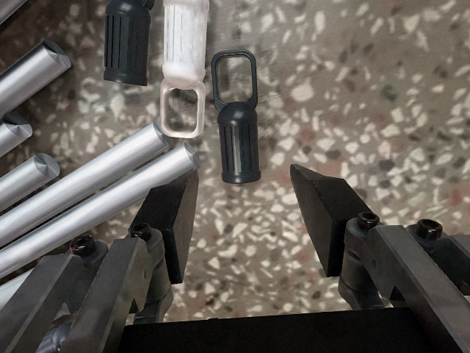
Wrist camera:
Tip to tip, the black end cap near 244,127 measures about 83mm.
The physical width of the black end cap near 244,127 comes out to 27mm.
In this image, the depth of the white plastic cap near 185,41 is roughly 170mm.
